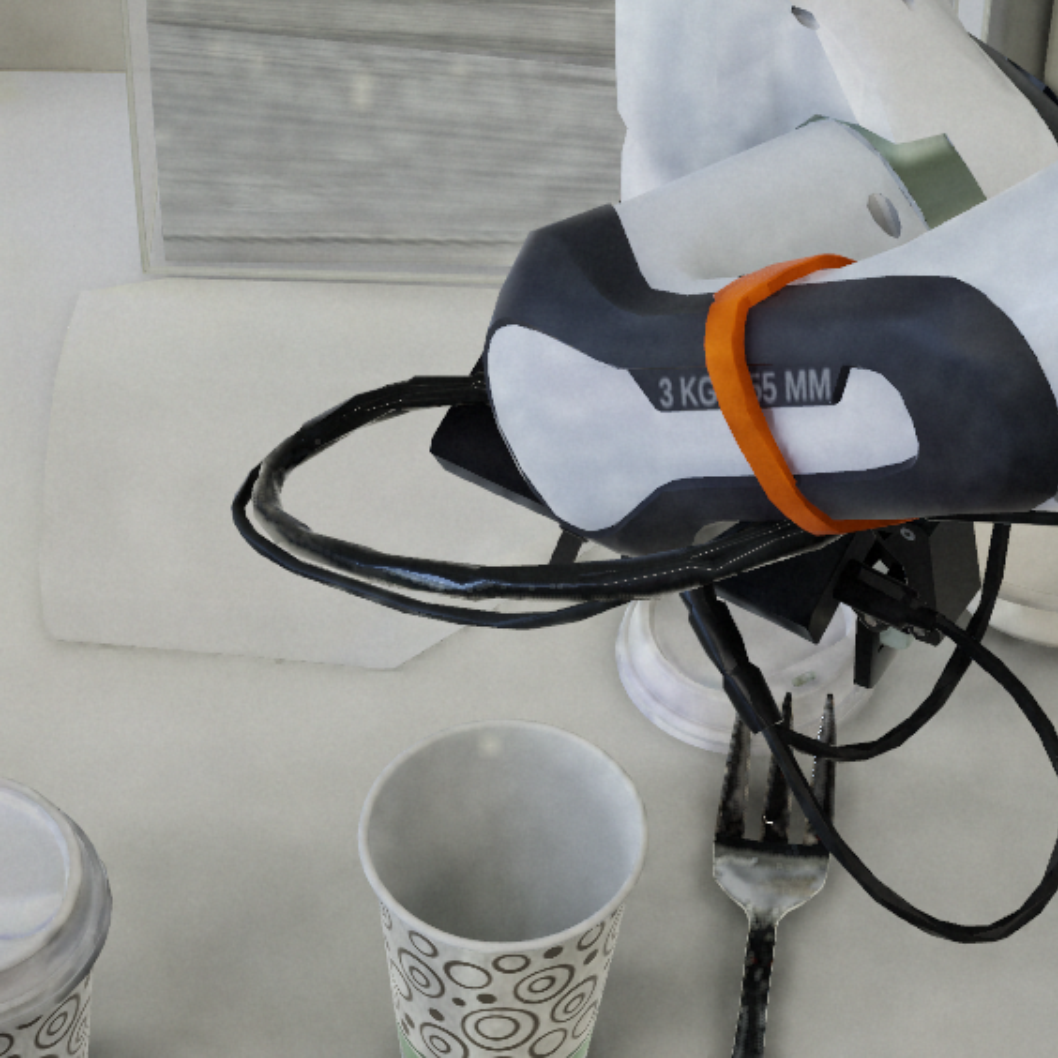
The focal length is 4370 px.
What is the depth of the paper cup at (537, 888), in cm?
130.6
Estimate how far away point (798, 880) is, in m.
1.447
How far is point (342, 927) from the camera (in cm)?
143.5
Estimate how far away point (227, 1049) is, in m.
1.401
